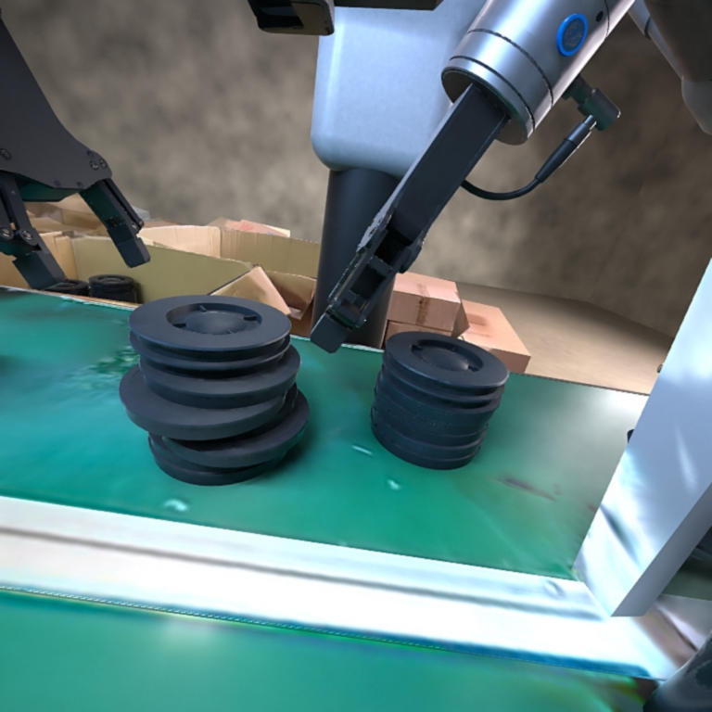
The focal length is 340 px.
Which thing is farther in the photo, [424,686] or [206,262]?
[206,262]

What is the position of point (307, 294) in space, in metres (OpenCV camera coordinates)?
(-0.154, -0.195, 1.071)

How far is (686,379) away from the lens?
16.8cm

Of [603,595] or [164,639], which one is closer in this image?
[164,639]

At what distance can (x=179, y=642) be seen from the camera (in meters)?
0.16

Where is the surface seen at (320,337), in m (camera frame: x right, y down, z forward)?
(-0.020, -0.010, 0.192)

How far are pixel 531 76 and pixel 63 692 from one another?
0.33 metres

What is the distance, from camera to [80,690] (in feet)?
0.47

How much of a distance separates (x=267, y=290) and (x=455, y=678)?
0.91 m

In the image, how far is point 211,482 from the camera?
243 mm

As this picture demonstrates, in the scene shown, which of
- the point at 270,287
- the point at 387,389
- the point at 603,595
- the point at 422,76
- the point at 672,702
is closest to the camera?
the point at 672,702

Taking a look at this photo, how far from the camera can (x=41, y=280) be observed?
0.632 feet

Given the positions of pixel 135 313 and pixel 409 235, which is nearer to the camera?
pixel 409 235

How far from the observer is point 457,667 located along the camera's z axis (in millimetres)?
171

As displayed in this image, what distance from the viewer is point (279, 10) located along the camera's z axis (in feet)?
0.59

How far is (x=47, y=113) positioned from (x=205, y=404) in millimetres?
206

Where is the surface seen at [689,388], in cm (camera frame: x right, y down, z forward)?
(16.4, 1.6, 16.7)

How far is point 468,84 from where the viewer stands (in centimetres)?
16.7

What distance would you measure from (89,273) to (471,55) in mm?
1301

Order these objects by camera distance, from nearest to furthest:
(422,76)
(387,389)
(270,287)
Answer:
(387,389)
(422,76)
(270,287)

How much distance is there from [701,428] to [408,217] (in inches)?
6.91

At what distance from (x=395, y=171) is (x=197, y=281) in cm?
81.1

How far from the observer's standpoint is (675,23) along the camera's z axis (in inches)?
8.14
